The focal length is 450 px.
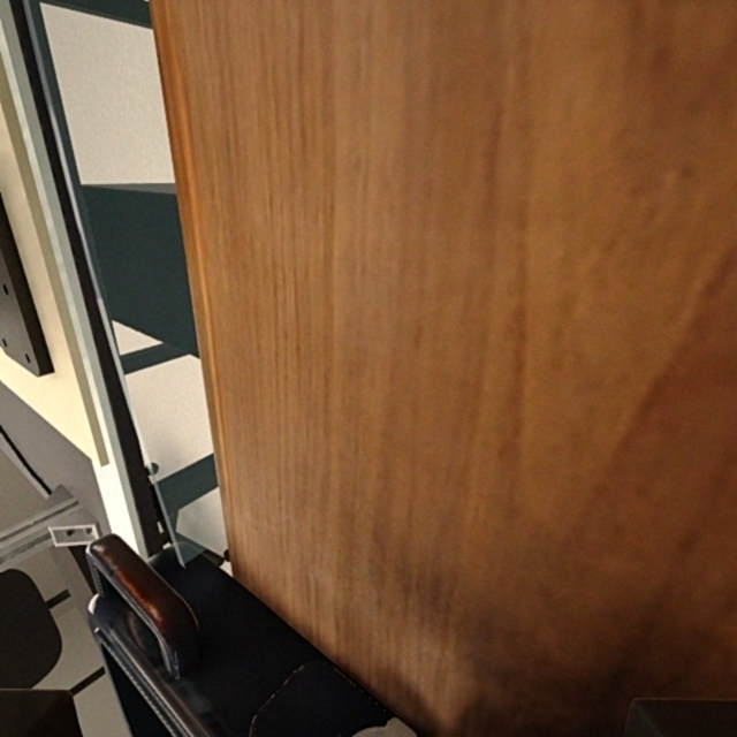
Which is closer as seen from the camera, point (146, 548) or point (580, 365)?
point (580, 365)

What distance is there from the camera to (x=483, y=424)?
0.301 ft

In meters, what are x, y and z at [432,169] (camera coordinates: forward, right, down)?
(0.081, 0.012, -0.036)

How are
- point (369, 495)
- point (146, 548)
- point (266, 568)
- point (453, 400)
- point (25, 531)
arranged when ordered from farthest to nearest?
point (25, 531)
point (146, 548)
point (266, 568)
point (369, 495)
point (453, 400)

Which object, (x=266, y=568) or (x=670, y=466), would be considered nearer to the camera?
(x=670, y=466)

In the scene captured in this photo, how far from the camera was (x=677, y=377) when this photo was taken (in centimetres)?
6.7

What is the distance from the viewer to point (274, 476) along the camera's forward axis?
14.9 centimetres

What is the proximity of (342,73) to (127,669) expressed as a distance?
0.699 ft

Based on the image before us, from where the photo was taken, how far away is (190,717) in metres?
0.149

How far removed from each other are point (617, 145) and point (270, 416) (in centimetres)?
11.1

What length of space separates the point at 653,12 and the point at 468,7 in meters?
0.027

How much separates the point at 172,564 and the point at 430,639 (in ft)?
0.444

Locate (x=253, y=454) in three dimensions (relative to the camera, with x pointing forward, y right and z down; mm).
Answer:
(153, -39, 29)

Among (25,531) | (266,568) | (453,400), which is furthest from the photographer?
(25,531)

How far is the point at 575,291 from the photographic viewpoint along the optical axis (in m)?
0.073

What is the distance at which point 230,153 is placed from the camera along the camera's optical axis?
11.3cm

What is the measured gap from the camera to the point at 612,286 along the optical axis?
69mm

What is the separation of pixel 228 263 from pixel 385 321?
0.056 metres

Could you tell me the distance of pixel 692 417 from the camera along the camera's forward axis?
6.8 centimetres

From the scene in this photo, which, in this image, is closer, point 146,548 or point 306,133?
point 306,133

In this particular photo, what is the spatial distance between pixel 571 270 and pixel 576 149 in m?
0.018

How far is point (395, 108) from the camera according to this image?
8.2 cm

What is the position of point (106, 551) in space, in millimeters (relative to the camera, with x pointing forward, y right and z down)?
(178, -104, 72)
